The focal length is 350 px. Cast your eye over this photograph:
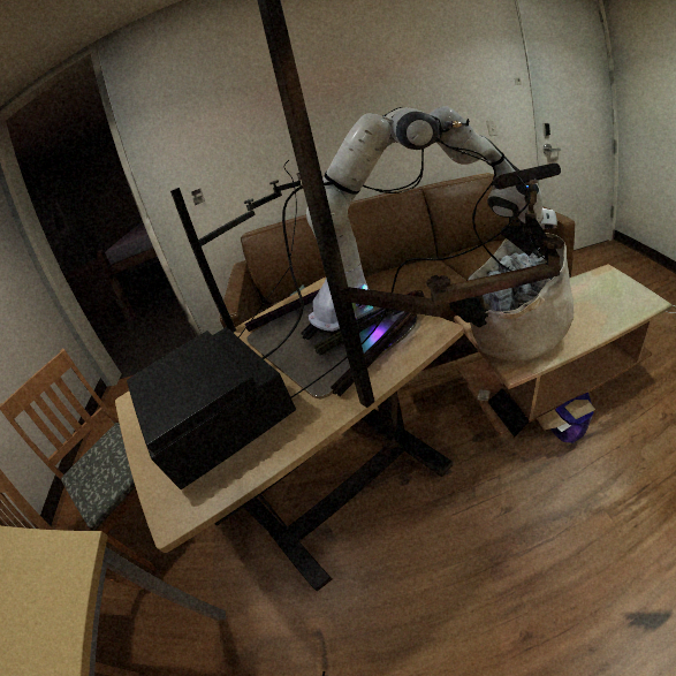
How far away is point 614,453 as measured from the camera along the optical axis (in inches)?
46.88

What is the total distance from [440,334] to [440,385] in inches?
37.32

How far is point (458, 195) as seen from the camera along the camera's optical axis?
79.84 inches

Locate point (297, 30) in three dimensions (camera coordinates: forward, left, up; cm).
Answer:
(148.1, 26.1, 175.6)

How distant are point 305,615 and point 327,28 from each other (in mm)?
2876

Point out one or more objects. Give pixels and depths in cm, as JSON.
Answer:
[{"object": "coffee table", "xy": [606, 301], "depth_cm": 134.9}, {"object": "purple container", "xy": [559, 420], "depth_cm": 130.2}, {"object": "dining chair", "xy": [101, 481], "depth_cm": 118.8}]

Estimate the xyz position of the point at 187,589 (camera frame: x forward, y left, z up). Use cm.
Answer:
(119.6, 67.0, -111.5)

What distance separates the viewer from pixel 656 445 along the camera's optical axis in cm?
111.1

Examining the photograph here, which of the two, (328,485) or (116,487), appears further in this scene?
(328,485)

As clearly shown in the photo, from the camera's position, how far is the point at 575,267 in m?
2.393

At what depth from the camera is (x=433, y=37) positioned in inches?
61.77

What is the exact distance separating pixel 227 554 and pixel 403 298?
140.8 cm

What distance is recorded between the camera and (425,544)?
3.930 ft

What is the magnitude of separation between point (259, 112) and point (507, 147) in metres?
1.695

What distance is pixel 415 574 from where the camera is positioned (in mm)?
1109

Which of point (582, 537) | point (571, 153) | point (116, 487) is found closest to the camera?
point (582, 537)

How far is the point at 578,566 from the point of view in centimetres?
90.3

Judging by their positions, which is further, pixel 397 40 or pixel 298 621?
pixel 397 40
